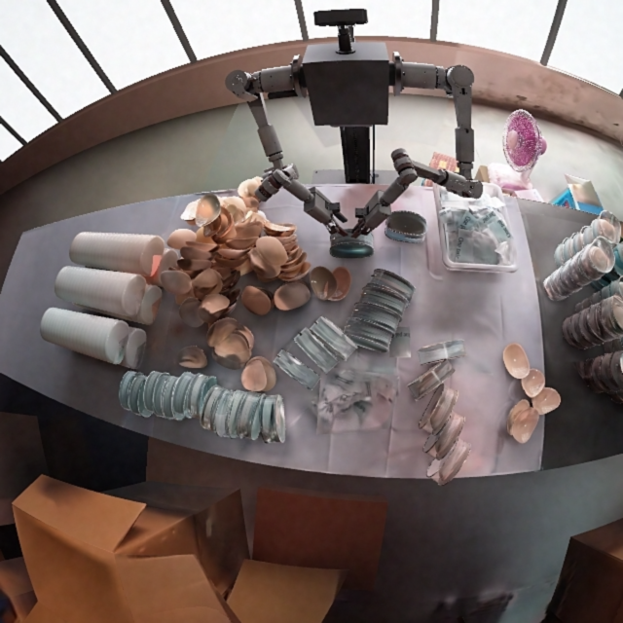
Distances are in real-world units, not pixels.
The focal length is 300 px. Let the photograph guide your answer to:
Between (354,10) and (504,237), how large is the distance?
0.911 metres

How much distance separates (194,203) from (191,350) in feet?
1.921

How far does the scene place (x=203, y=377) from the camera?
3.264ft

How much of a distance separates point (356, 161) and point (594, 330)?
4.372ft

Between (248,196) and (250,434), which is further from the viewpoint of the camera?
(248,196)

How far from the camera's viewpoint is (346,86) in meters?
0.791

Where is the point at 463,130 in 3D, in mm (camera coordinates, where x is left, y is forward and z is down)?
(-490, 771, -581)

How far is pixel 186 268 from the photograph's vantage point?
0.994m

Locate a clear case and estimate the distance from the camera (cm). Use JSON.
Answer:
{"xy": [385, 282], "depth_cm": 97.2}

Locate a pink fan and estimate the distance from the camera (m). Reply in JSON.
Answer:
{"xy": [524, 150], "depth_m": 1.084}

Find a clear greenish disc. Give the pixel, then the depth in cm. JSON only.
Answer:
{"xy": [200, 382], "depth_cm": 97.3}

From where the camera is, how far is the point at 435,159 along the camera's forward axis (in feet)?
5.044

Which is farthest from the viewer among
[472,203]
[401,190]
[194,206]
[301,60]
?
[194,206]

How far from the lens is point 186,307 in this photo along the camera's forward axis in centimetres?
101.6

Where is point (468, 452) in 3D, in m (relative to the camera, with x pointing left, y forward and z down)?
(-0.484, 0.779, 0.433)

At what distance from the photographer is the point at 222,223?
1021 millimetres

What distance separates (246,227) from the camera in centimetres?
106.2

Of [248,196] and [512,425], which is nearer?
[512,425]

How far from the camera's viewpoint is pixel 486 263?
0.950 m

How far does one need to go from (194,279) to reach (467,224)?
993 mm
